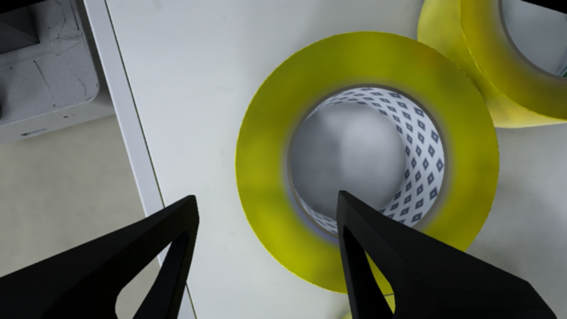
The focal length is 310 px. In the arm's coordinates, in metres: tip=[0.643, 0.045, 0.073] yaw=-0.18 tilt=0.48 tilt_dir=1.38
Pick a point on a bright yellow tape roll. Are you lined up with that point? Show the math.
Bright yellow tape roll: at (454, 194)
Where the gripper would land: (269, 197)
Gap right in the image ≈ 0.093 m
Gap up in the image ≈ 0.001 m
Image right, in the arm's axes = (cos(yaw), sin(yaw)) = (cos(-0.18), sin(-0.18)) = (0.984, -0.179)
Image up, in the arm's axes = (-sin(yaw), cos(yaw)) = (0.179, 0.984)
Move = gap right · image right + gap up · image up = 0.093 · (0.984, -0.179) + 0.001 · (0.179, 0.984) = (0.092, -0.016) m
New position = tip + move = (0.643, 0.045) + (0.092, -0.016) = (0.735, 0.029) m
Distance to move = √(0.092² + (-0.016)²) = 0.093 m
Lined up (within 0.02 m)? 0.093 ≥ 0.02, so no
